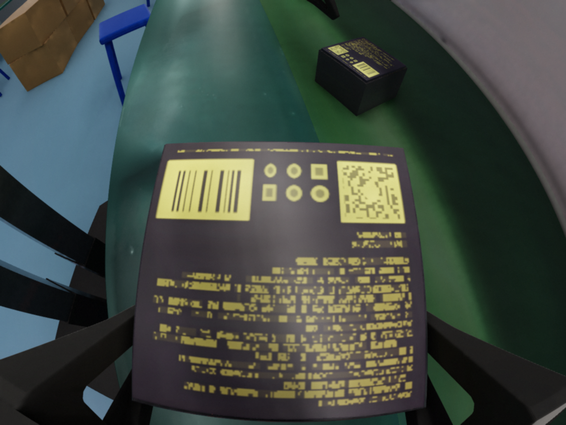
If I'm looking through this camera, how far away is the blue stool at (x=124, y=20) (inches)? 40.1
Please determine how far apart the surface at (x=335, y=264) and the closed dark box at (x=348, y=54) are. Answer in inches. 14.3
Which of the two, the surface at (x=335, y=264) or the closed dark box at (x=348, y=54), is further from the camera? closed dark box at (x=348, y=54)
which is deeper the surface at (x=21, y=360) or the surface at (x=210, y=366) surface at (x=210, y=366)
